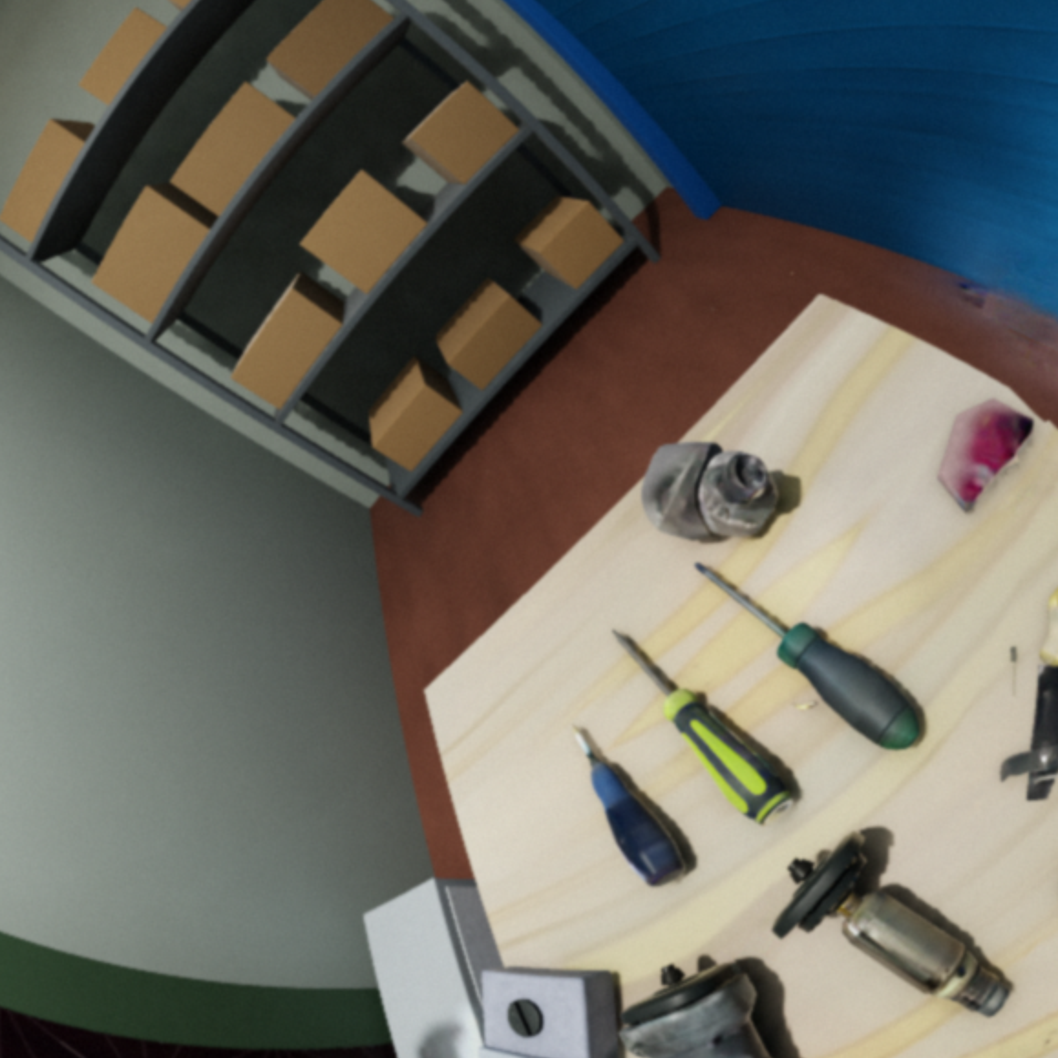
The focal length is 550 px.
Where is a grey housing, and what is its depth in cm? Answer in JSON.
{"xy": [682, 479], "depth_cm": 40.8}
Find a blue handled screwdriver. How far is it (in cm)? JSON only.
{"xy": [622, 812], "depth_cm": 34.5}
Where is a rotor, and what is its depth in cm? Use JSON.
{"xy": [936, 960], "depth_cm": 15.8}
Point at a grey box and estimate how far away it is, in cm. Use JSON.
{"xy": [538, 1011], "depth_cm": 27.6}
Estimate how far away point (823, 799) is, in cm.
28.3
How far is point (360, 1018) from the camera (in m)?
0.619
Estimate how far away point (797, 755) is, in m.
0.311
